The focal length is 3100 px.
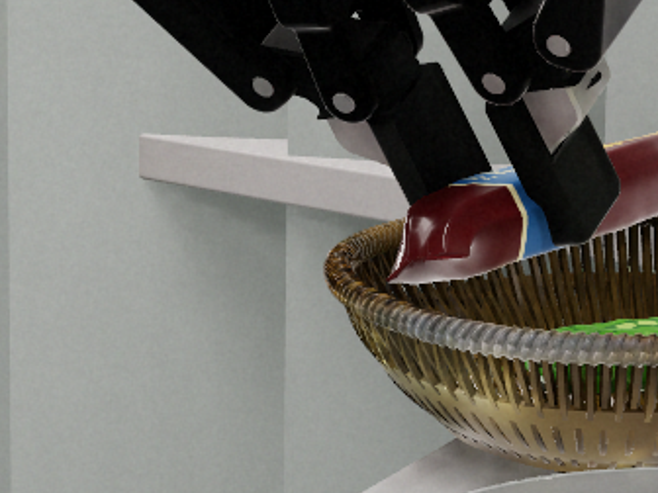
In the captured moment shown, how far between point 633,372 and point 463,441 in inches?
3.83

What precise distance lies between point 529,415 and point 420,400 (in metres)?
0.057

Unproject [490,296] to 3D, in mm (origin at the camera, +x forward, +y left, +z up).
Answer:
(1153, -60, -19)

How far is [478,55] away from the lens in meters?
0.610

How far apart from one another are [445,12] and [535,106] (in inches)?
1.14

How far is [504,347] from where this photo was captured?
96.2cm

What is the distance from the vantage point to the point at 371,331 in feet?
3.361

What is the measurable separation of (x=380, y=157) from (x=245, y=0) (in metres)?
0.045

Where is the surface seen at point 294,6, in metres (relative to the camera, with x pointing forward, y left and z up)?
(0.619, 0.007, 0.048)

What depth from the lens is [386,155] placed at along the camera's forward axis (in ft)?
2.112

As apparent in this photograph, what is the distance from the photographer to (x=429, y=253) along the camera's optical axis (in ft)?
2.000

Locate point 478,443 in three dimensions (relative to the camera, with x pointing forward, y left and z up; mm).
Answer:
(1026, -50, -65)

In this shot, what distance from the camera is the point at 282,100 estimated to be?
25.36 inches

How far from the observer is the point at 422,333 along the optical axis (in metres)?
0.983

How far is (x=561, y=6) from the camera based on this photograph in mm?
592

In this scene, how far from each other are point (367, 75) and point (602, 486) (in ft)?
1.052

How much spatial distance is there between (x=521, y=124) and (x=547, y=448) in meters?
0.383

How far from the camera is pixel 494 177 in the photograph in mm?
644
